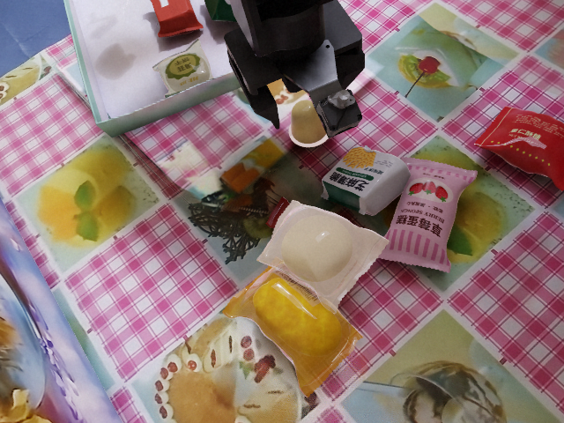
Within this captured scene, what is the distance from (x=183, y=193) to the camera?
52.2 cm

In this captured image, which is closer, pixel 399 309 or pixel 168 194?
pixel 399 309

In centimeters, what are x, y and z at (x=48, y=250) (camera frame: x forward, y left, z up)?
(51.4, 23.5, -4.0)

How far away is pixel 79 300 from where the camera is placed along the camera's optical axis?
0.483 m

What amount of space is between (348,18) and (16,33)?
0.482 m

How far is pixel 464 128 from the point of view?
508mm

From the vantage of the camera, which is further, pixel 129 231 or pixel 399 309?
pixel 129 231

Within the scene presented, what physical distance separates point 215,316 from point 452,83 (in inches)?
13.32

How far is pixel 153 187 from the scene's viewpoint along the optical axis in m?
0.530

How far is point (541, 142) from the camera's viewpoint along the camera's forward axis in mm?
452

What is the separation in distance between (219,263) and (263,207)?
0.070 meters

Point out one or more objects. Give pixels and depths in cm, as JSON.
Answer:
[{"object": "yellow snack pack", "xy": [306, 342], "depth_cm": 38.6}, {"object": "pink cake pack", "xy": [423, 246], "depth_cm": 42.7}, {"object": "translucent snack packet", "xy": [321, 260], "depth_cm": 39.7}, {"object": "red snack pack", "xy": [525, 143], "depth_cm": 45.5}, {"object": "small red candy pack", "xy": [273, 220], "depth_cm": 47.5}, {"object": "white cracker pack", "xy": [372, 174], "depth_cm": 44.8}]

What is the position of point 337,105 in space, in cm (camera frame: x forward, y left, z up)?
(36.7, -4.0, 7.6)

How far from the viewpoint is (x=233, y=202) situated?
50.9cm

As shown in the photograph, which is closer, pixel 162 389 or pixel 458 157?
pixel 162 389

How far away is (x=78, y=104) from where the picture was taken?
23.50 inches

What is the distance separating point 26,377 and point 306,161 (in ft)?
1.012

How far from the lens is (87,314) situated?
47.5 cm
